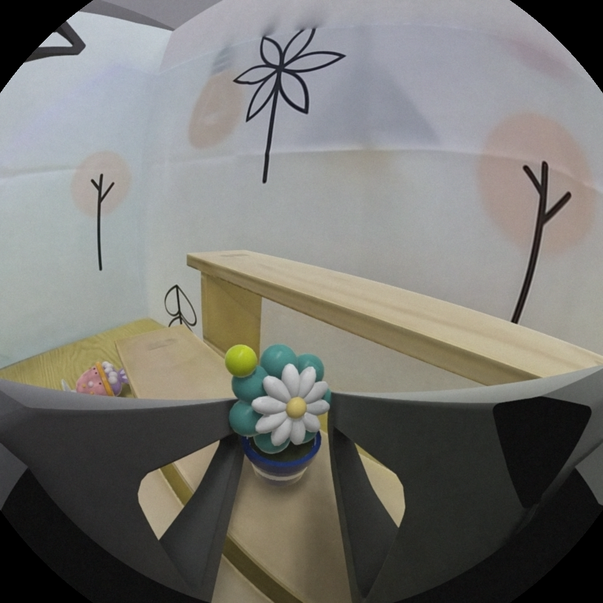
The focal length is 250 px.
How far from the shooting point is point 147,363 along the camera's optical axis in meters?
0.133

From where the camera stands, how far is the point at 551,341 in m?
0.073

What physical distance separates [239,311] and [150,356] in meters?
0.080

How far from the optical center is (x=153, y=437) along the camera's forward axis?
28mm

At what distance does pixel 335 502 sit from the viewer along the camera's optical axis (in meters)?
0.069

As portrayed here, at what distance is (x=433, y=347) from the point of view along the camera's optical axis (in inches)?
2.85

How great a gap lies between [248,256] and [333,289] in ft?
0.312

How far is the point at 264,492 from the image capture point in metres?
0.070

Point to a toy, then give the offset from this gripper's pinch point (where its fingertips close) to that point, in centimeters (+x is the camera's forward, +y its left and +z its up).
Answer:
(269, 443), offset (-2.0, 0.3, 0.0)

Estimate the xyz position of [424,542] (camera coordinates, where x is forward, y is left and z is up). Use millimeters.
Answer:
(14, -12, -23)

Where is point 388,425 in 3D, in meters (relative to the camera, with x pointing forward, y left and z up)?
(0.028, -0.011, -0.016)

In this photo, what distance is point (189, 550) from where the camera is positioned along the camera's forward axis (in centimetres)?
3.3

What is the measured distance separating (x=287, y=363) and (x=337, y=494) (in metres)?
0.039

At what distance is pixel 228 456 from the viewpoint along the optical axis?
0.201 feet

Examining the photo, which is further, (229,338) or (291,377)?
(229,338)

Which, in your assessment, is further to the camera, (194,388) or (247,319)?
(247,319)

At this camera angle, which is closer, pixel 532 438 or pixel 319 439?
pixel 532 438

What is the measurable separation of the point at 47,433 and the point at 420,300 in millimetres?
130
